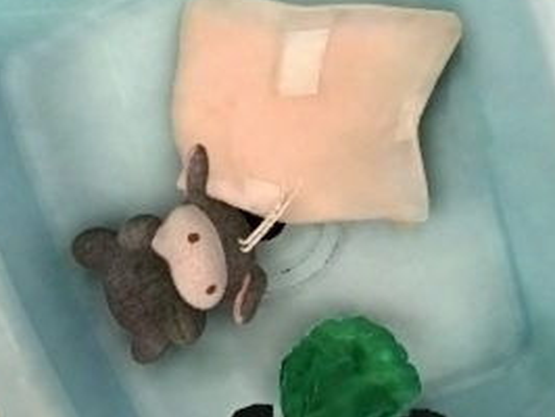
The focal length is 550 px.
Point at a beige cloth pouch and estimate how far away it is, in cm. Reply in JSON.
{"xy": [322, 126], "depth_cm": 16.8}
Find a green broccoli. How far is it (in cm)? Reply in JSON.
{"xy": [347, 390], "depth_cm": 17.0}
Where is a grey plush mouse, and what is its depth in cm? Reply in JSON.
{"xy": [155, 295], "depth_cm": 18.1}
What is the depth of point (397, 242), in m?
0.198
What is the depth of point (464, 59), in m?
0.176
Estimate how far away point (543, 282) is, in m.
0.182
